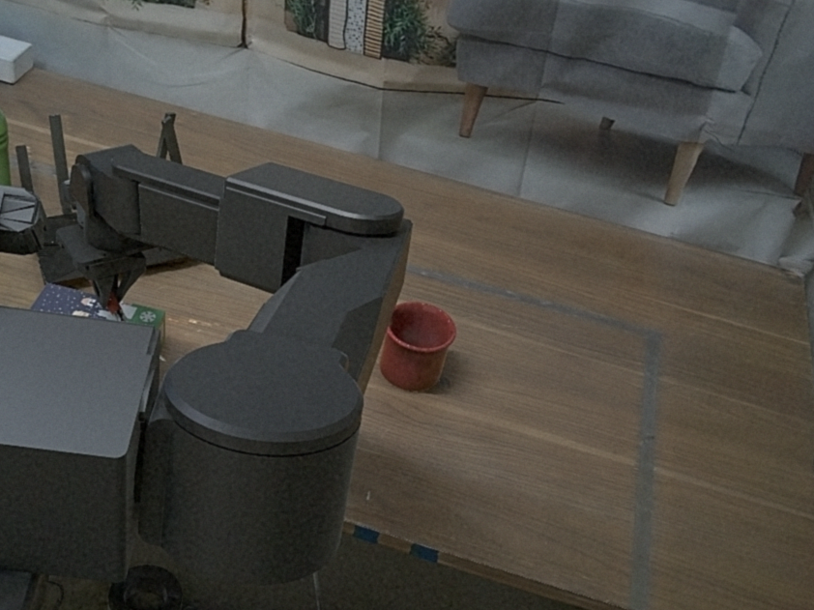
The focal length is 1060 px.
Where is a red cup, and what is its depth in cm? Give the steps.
Pixel: (401, 357)
Opposite edges: (401, 388), (431, 305)
Size in pixels = √((431 - 401)² + (388 - 305)²) = 88 px
Actual size ≈ 11.4 cm
Distance = focal length · actual size / size in pixels = 1060 · 11.4 / 88 = 137.3 cm
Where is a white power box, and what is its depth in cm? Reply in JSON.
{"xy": [13, 53], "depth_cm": 176.5}
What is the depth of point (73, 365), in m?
0.619
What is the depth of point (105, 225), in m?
1.142
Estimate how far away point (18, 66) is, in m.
1.773
